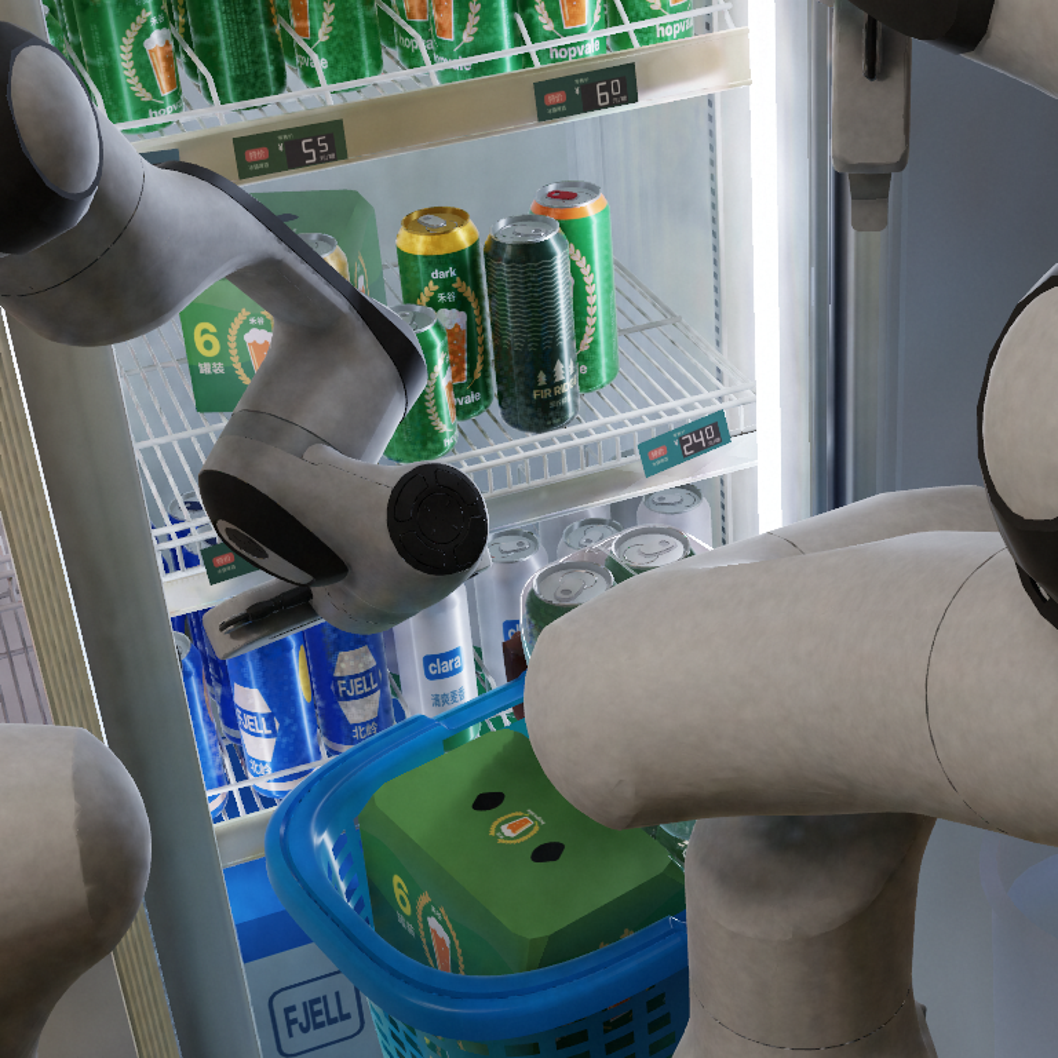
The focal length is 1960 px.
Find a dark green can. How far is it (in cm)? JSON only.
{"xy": [543, 351], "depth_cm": 152.8}
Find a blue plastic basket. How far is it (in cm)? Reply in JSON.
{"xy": [340, 798], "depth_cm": 132.2}
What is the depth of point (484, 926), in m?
1.201
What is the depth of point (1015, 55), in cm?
67.4
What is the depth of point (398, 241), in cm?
153.3
